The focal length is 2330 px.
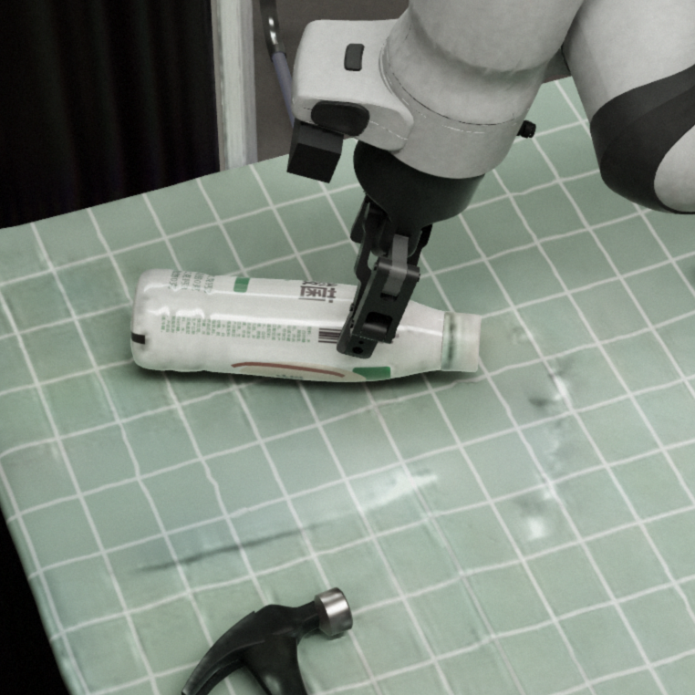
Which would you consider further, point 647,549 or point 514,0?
point 647,549

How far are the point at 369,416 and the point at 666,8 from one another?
1.208 ft

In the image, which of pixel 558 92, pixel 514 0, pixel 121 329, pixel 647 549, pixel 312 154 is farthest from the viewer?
pixel 558 92

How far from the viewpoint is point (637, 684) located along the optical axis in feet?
4.374

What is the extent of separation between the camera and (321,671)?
1.338 meters

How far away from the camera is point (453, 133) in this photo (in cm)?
126.6

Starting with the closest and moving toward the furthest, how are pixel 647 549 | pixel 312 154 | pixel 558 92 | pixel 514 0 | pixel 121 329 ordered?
pixel 514 0 → pixel 312 154 → pixel 647 549 → pixel 121 329 → pixel 558 92

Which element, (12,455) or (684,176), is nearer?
(684,176)

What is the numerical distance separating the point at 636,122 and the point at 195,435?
400 millimetres

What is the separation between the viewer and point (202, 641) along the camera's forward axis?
1.355m

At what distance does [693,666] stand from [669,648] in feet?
0.058

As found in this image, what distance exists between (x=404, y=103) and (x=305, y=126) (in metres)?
0.060

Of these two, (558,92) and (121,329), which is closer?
(121,329)

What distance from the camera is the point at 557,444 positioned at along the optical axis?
145.1cm

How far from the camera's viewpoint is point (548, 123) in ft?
5.386

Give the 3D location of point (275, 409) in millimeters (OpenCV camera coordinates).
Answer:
(-45, 39, 1470)

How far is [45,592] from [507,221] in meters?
0.420

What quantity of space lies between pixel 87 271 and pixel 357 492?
258 mm

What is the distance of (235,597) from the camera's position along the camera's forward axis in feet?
4.513

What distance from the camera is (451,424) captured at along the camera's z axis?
146.2 cm

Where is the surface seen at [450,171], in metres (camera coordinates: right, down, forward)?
(0.057, -0.097, 1.291)

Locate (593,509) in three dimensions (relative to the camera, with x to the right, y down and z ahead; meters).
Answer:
(0.150, 0.099, 1.416)

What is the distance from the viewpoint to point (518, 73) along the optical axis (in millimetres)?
1236
